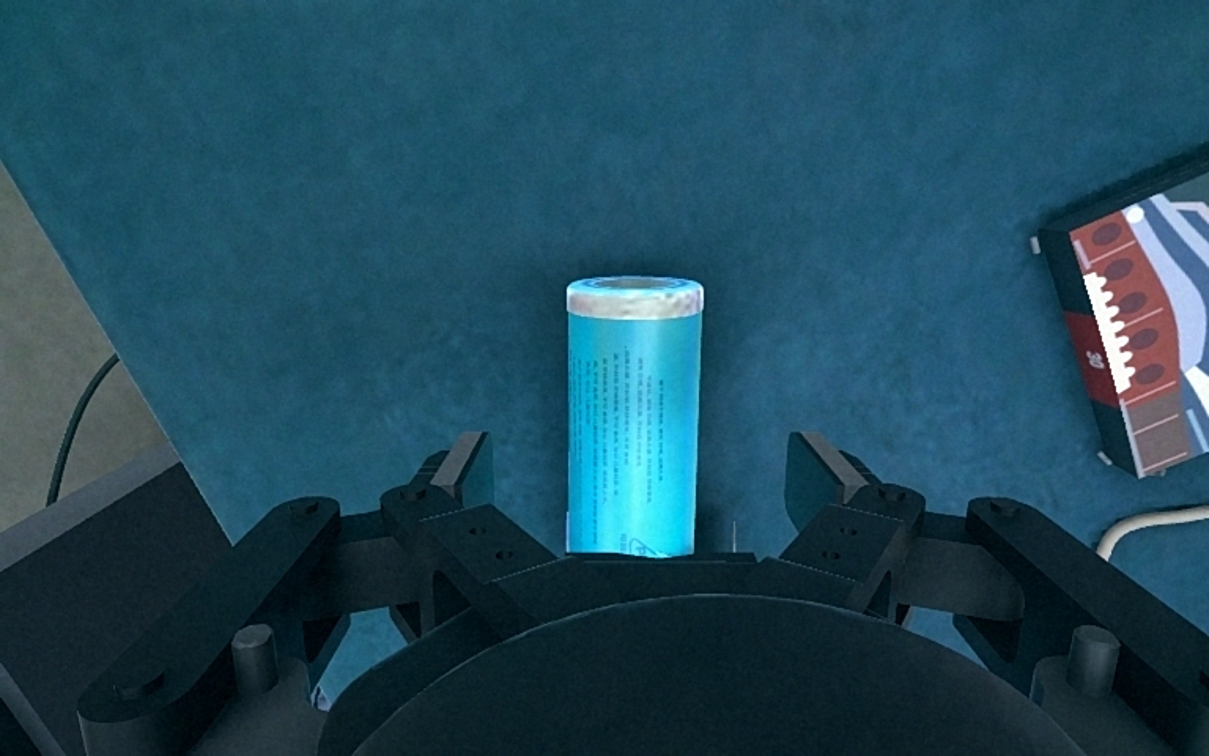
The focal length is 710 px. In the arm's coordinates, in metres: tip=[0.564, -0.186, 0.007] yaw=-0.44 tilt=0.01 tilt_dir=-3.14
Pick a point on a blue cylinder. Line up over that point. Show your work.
Blue cylinder: at (624, 323)
Spot straight below the gripper: (634, 416)
Error right in the image ≈ -0.004 m
Error up in the image ≈ 0.029 m
Image right, in the arm's axes = (cos(yaw), sin(yaw)) = (cos(-0.44), sin(-0.44)) = (0.905, -0.426)
Image up, in the arm's axes = (-sin(yaw), cos(yaw)) = (0.426, 0.905)
Move = error right * image right + error up * image up = -0.004 * (0.905, -0.426) + 0.029 * (0.426, 0.905) = (0.009, 0.028) m
New position = tip + move = (0.564, -0.186) + (0.009, 0.028) = (0.573, -0.158) m
Distance to move = sqrt(0.009^2 + 0.028^2) = 0.029 m
Lined up before moving (within 0.02 m)? 0.029 >= 0.02, so no
